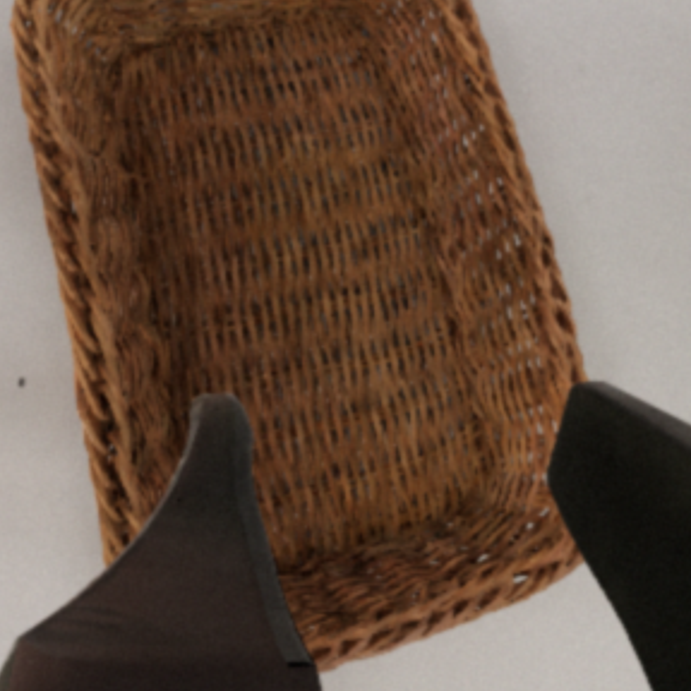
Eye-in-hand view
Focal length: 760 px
By my estimate, the spot at pixel column 387, row 142 is 13.3 inches from the camera.
The camera depth at the spot at pixel column 109, row 25 is 11.6 inches.
From the lens, the brown wicker basket located at column 92, row 123 is about 11.3 inches away.
The spot at pixel column 176, row 245 is farther from the camera than the spot at pixel column 620, row 572 by 7.5 inches.
